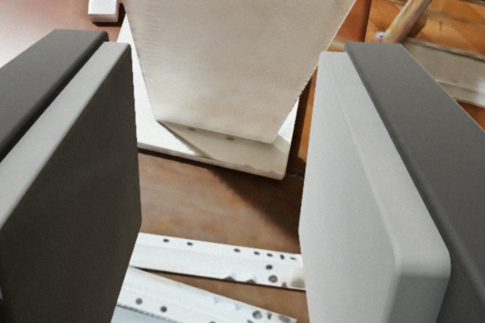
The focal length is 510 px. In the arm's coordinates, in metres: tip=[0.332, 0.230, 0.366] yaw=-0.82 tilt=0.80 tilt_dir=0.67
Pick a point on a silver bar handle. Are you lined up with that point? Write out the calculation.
Silver bar handle: pixel (106, 8)
Spot straight below the gripper: (191, 270)
Offset right in the picture ≈ -0.090 m
Offset up in the picture ≈ 0.214 m
Picture right, in the arm's axes = (cos(yaw), sin(yaw)) = (cos(-0.82), sin(-0.82)) = (0.682, -0.731)
Picture up, in the arm's axes = (-sin(yaw), cos(yaw)) = (0.731, 0.682)
Move = offset right · picture right + offset up · picture up = -0.090 · (0.682, -0.731) + 0.214 · (0.731, 0.682) = (0.095, 0.212) m
New position = tip + move = (0.332, 0.230) + (0.095, 0.212) = (0.427, 0.442) m
Length of the move = √(0.095² + 0.212²) = 0.232 m
Lined up (within 0.02 m)? 0.232 ≥ 0.02, so no
